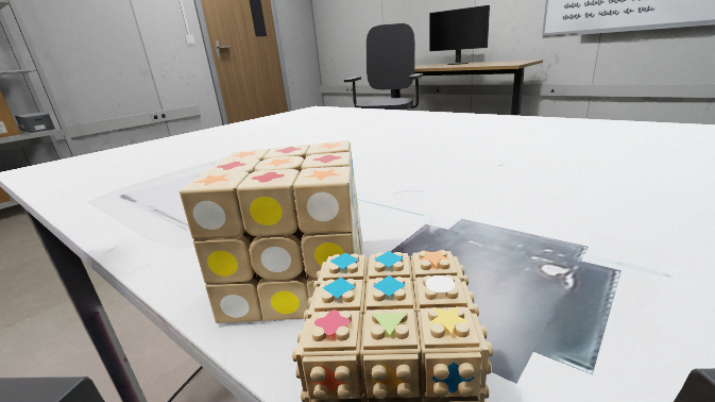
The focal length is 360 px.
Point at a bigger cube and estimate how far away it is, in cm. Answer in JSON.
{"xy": [251, 229], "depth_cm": 19.7}
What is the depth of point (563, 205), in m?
0.350
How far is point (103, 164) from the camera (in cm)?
62.9
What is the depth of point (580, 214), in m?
0.331
